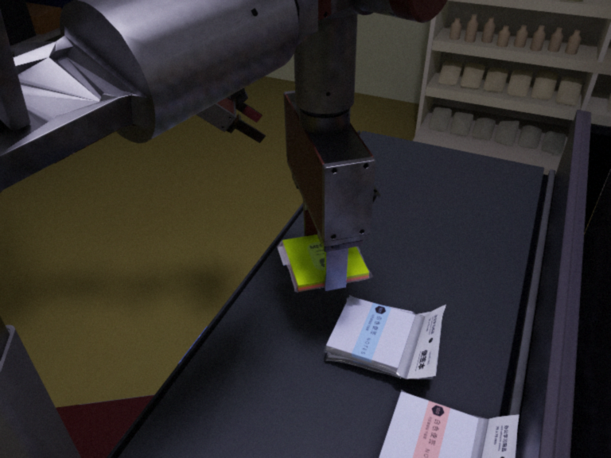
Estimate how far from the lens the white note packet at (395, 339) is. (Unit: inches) around 22.4 inches
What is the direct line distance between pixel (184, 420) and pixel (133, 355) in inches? around 63.7 inches
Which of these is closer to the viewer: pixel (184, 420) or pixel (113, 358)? pixel (184, 420)
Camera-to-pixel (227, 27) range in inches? around 10.6 inches
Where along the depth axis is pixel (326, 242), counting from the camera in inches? around 18.7 inches
